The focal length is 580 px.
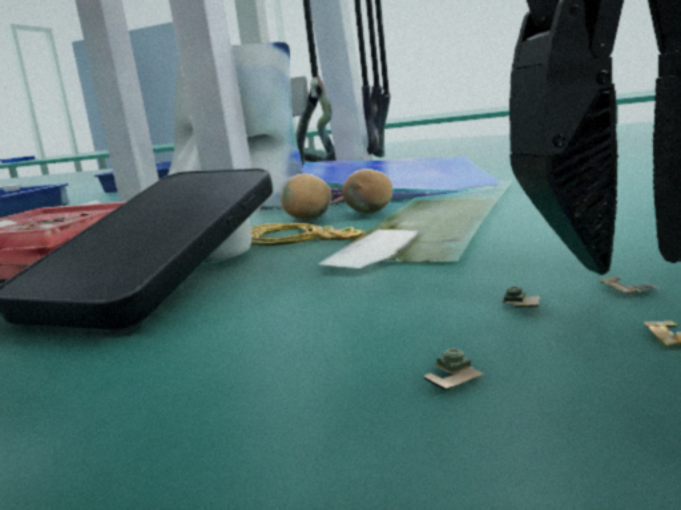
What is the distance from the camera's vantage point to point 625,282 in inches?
9.45

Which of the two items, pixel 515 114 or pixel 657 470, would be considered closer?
pixel 657 470

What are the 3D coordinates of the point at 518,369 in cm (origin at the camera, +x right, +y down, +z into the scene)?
(5.3, 3.4, 17.5)

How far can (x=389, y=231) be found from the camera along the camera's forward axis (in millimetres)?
370

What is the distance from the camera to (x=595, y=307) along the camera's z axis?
21.7 centimetres

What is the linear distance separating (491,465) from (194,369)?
0.361 ft

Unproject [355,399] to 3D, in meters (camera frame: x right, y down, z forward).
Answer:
(0.004, 0.042, 0.169)

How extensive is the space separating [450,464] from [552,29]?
0.457 feet

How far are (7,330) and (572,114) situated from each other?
0.805 feet

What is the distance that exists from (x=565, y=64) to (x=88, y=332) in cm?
21.0

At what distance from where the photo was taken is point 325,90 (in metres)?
0.76

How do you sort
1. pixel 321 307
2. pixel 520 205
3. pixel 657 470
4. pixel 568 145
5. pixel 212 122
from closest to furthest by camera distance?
1. pixel 657 470
2. pixel 568 145
3. pixel 321 307
4. pixel 520 205
5. pixel 212 122

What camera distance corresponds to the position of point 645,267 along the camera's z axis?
0.26 m

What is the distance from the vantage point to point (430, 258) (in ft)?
1.00

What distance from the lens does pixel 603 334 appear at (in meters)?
0.19

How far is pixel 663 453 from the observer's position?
12.8 centimetres

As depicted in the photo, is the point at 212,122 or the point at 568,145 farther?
the point at 212,122

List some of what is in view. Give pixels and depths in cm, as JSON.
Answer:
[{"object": "white paper slip", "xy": [382, 246], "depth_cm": 33.4}, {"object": "brown ball", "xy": [363, 183], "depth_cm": 43.8}, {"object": "black rectangular slab", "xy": [75, 275], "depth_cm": 26.3}]
